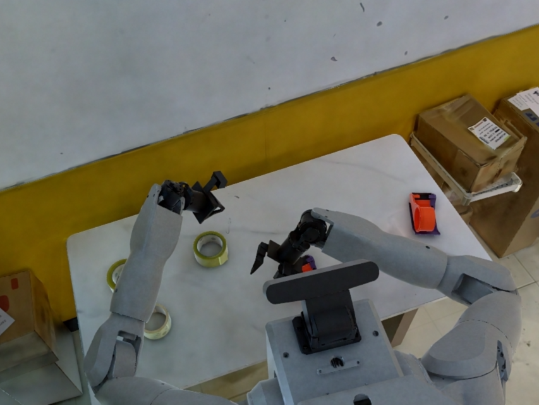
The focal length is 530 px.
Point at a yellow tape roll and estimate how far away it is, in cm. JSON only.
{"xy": [217, 236], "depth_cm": 161.4}
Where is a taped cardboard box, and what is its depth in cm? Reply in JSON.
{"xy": [492, 159], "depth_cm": 176.8}
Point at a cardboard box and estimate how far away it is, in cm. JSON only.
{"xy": [13, 288], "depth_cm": 182.5}
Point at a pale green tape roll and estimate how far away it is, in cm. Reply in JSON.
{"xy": [155, 336], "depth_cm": 146.6}
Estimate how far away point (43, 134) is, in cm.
146.3
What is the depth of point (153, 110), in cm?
152.8
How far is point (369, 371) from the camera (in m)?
0.803
